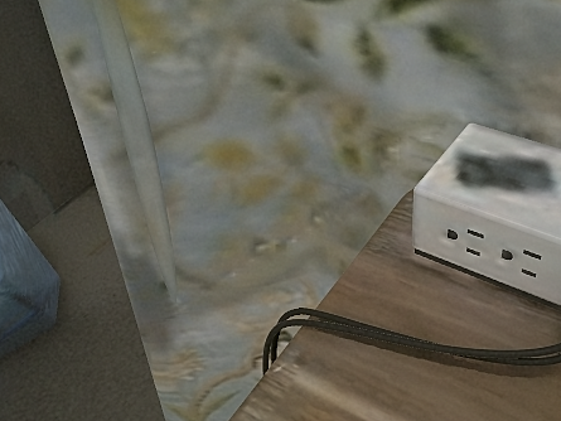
camera to pixel (300, 40) longer than camera to pixel (493, 276)?
Answer:
Yes
camera to pixel (405, 305) longer than camera to pixel (549, 13)?
Answer:
Yes
camera to pixel (190, 58) longer than camera to pixel (448, 196)?
Answer:
Yes
Estimate how far from the lens pixel (237, 351) is. Measure in m. Leave out the unit.
Answer:
0.620
